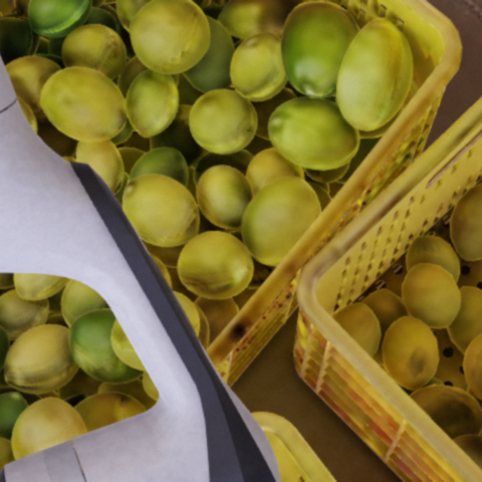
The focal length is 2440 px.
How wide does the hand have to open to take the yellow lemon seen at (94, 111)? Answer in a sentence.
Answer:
The yellow lemon seen at (94, 111) is roughly 0.07 meters across.
